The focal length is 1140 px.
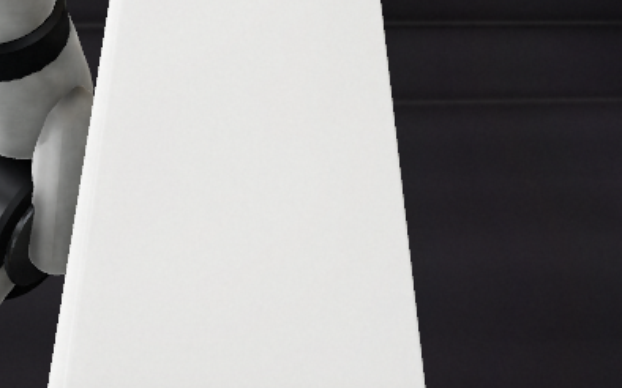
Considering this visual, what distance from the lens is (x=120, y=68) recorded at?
92 mm

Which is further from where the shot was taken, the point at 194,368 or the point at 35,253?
the point at 35,253

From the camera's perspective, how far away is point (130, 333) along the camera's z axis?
0.242 ft

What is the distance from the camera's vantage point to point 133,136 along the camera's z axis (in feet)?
0.284

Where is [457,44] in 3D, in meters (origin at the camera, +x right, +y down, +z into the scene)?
(0.199, -0.204, 1.566)

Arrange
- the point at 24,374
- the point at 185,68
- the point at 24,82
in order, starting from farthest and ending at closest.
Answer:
the point at 24,374 > the point at 24,82 > the point at 185,68

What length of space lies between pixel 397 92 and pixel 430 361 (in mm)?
370

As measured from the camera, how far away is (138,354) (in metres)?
0.073

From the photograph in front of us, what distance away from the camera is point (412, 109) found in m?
1.516

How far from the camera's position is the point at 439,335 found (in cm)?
147.5

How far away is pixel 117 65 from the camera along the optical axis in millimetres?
92

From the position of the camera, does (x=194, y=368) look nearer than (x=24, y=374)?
Yes

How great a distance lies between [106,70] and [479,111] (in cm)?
144.9

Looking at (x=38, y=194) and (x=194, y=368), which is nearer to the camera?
(x=194, y=368)

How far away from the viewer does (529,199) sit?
1527 millimetres

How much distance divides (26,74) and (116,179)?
47.1 centimetres

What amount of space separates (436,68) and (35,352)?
0.657m

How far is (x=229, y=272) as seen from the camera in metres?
0.078

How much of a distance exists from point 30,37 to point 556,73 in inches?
45.95

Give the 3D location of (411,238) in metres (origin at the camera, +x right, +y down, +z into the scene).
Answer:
(0.128, 0.058, 1.471)

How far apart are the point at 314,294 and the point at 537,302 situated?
1.435m

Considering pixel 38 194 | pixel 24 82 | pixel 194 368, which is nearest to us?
pixel 194 368

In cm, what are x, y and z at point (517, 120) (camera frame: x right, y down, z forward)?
(27.0, -9.7, 151.4)
